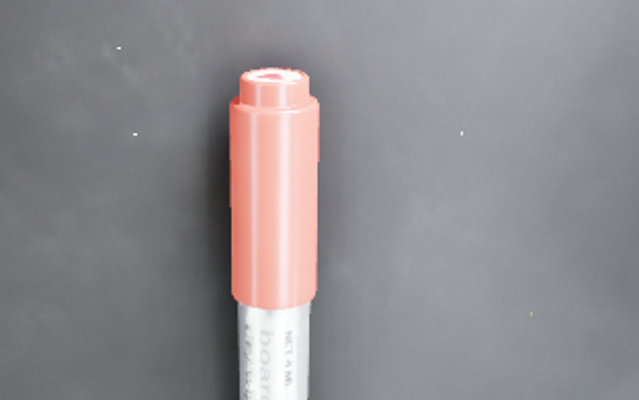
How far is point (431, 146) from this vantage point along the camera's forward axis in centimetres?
19.3

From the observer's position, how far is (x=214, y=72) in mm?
183

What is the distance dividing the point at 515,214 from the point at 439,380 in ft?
0.15

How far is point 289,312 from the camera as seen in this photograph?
0.604ft

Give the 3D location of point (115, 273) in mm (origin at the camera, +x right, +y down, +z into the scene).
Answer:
(-49, 17, 196)

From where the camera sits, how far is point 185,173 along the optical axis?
19.0 cm

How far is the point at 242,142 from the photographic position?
0.17 metres

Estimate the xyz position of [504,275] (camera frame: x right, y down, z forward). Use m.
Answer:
(0.044, 0.019, 0.205)

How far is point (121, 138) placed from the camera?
186 mm

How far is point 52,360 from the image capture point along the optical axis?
0.20m

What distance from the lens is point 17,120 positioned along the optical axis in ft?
0.60

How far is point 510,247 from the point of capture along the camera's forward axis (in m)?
0.20

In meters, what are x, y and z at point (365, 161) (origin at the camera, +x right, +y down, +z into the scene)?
(0.010, -0.008, 0.192)
